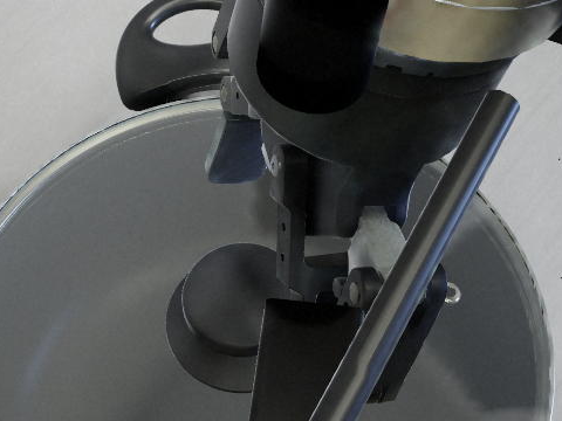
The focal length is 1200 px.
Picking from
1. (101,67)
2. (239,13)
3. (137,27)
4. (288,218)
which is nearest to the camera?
(239,13)

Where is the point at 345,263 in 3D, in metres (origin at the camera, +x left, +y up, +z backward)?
(-0.019, -0.016, -0.358)

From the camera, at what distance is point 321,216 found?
0.341 m

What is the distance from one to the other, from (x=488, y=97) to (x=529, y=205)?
52.0cm

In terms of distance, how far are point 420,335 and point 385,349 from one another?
0.677 feet

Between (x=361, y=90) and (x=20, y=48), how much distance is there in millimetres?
549

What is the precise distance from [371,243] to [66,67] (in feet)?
1.347

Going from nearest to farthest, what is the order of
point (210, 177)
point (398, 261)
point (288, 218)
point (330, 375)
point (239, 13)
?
point (398, 261)
point (330, 375)
point (239, 13)
point (288, 218)
point (210, 177)

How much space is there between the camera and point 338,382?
0.126 metres

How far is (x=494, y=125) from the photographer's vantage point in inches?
5.41

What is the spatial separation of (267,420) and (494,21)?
0.101 meters

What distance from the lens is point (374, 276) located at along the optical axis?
31.3cm

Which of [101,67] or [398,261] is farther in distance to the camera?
[101,67]

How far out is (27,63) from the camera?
696mm

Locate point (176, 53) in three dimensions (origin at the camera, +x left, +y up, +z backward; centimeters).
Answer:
(4.9, 7.4, -56.2)

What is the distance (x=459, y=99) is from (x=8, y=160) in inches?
16.15

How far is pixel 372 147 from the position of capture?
30.9cm

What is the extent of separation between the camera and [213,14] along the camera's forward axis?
0.716m

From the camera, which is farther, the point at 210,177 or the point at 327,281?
the point at 210,177

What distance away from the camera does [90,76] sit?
692 millimetres

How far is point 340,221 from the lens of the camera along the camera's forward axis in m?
0.330

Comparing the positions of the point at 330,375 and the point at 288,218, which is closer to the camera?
the point at 330,375

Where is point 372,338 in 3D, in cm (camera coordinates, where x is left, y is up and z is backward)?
(-1.0, -1.4, -12.7)
